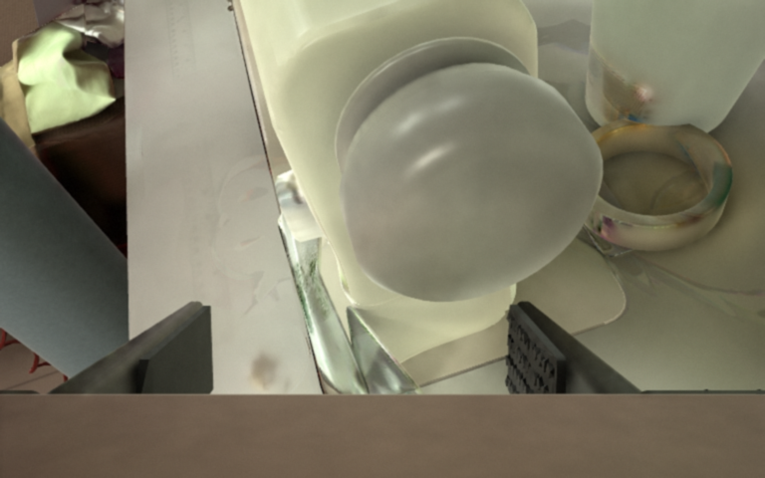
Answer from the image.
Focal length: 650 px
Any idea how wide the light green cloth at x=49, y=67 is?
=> 15.4 centimeters
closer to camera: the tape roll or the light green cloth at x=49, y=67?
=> The tape roll
